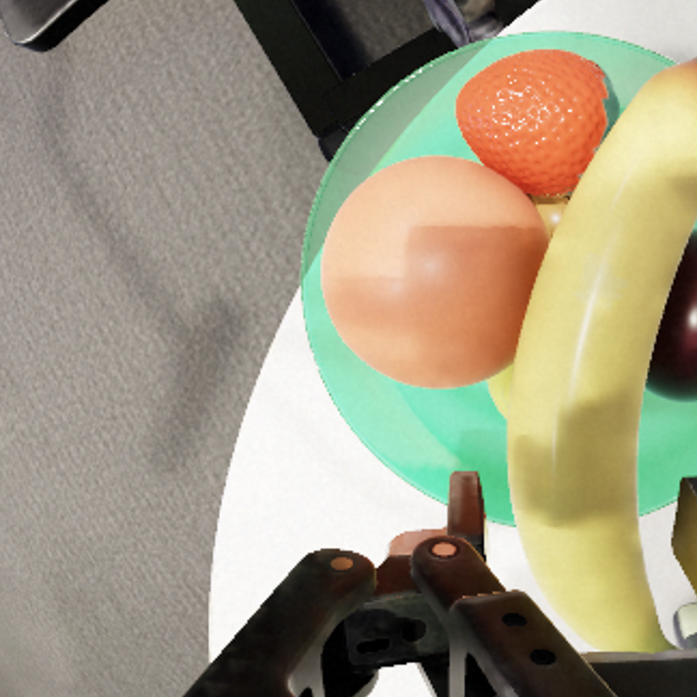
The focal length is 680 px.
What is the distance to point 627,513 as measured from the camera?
16.2 centimetres

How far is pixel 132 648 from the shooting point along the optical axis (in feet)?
4.191

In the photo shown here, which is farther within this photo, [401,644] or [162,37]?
[162,37]

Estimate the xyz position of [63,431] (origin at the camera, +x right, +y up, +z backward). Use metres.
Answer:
(-0.561, -0.146, -1.243)

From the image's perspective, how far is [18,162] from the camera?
1.201 meters

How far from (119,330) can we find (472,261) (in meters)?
1.102

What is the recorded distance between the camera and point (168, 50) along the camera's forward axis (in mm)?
1091

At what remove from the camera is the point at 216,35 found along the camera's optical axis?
41.93 inches

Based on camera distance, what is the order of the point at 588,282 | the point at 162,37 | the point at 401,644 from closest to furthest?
the point at 401,644 → the point at 588,282 → the point at 162,37

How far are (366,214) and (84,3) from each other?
205mm

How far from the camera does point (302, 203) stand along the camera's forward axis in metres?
1.059

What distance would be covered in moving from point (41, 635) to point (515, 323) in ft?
5.044

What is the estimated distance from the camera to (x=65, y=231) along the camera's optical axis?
1186 mm

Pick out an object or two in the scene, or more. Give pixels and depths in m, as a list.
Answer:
- orange fruit (401, 235): 0.172 m
- yellow banana (586, 334): 0.156 m

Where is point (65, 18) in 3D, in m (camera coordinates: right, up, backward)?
(-0.136, 0.157, -0.278)

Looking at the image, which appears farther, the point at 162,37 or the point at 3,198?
the point at 3,198

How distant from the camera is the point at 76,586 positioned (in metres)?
1.293
